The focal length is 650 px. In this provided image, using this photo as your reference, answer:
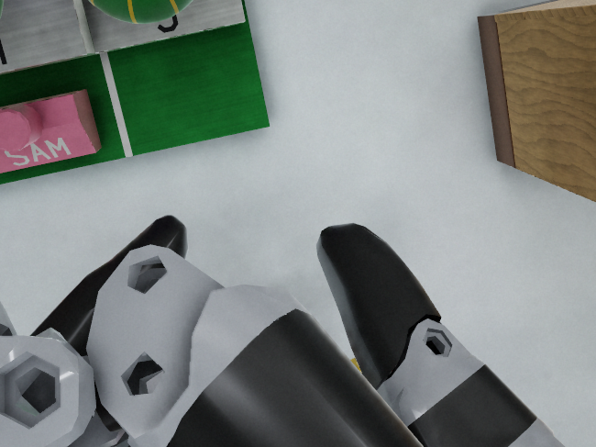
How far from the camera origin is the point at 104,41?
0.228 metres

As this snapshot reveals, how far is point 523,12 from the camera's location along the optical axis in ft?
0.756

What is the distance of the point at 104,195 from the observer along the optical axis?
0.890 feet

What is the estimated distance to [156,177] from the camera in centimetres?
27.2

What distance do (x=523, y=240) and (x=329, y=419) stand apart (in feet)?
0.917

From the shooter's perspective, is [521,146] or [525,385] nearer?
[521,146]

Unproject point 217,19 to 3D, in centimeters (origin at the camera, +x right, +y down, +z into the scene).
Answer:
(-2.9, -7.4, 23.1)

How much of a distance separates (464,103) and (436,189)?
0.127 feet

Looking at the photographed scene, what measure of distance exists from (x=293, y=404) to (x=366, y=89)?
24.5 centimetres

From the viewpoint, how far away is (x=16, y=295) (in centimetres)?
27.8

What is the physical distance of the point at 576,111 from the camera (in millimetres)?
213

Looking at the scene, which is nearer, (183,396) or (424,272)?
(183,396)

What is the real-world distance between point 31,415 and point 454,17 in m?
0.262

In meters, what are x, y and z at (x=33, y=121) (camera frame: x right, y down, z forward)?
(-0.090, -0.035, 0.215)

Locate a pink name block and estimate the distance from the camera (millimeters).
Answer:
(63, 139), 233 millimeters

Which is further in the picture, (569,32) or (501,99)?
(501,99)

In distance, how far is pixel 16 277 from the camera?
27.6 centimetres

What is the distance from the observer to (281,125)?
0.894 feet
